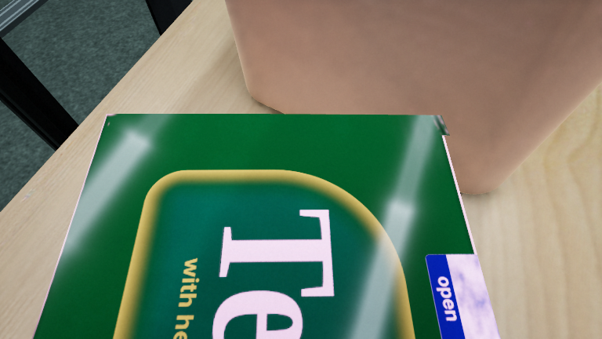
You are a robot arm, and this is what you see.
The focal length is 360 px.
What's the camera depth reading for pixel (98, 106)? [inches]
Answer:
8.2in.
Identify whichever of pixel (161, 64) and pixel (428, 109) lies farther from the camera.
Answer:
Pixel (161, 64) is farther.
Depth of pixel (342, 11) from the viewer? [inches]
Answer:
I'd say 4.8in.
